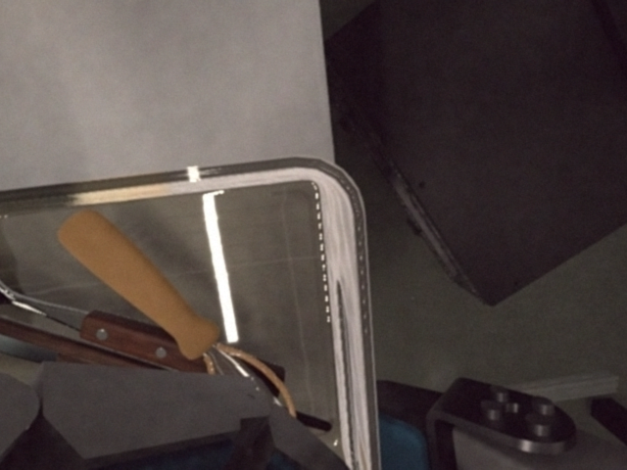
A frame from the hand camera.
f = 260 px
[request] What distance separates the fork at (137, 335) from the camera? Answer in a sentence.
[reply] The fork at (137, 335) is at a depth of 11.9 cm.
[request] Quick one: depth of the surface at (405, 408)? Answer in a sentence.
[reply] The camera's distance to the surface at (405, 408) comes out to 7.4 cm.
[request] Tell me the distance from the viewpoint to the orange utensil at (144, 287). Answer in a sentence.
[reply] The camera sees the orange utensil at (144, 287) at a depth of 11.2 cm.
